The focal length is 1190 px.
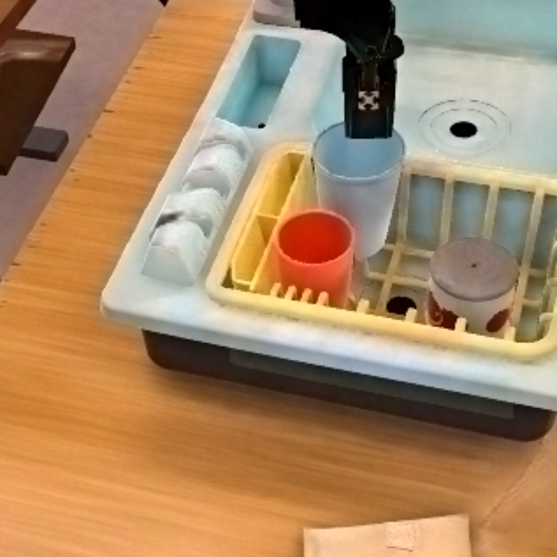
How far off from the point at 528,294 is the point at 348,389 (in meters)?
0.12

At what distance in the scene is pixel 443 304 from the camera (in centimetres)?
62.0

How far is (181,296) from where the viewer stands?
631mm

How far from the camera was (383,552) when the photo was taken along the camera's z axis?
0.60 m

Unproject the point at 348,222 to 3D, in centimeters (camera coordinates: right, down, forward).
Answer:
(3.8, -3.0, 63.8)

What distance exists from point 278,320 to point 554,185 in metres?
0.18

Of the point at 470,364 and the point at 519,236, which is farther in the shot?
the point at 519,236

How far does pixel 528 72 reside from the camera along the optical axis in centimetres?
85.2

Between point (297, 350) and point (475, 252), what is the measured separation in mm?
108

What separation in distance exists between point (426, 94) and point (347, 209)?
21.6cm

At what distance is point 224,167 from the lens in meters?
0.68

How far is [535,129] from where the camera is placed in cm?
80.9

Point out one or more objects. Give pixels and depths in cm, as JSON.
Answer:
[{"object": "yellow dish rack", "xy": [252, 262], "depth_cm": 66.2}]

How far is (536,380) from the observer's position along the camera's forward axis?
58.5 centimetres

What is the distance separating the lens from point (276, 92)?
0.81 meters

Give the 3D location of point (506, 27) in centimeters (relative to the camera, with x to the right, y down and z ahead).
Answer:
(16.3, -18.0, 85.9)
